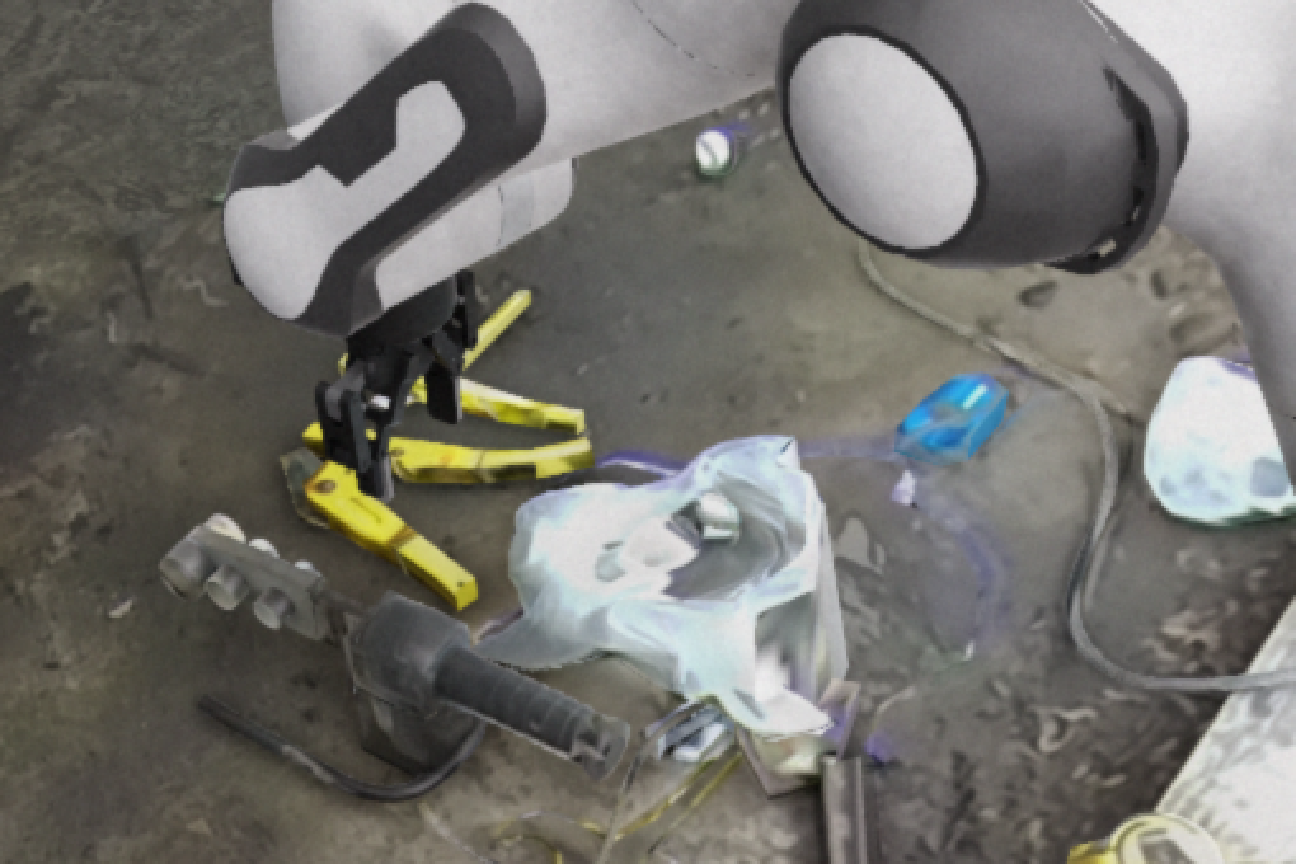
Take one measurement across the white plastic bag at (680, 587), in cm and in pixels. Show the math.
True span ≈ 17.5 cm
Edges: (653, 684), (723, 442)
Span in pixels = √((723 - 653)² + (684 - 442)²) = 252 px
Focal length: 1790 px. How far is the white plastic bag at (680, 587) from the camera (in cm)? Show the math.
Distance from the camera = focal length · true span / span in pixels = 1790 · 17.5 / 252 = 124.3 cm
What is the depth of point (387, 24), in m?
0.857
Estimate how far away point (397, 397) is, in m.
1.048
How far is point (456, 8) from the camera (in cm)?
68.0
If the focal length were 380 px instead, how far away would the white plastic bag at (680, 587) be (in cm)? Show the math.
Distance from the camera = focal length · true span / span in pixels = 380 · 17.5 / 252 = 26.4 cm
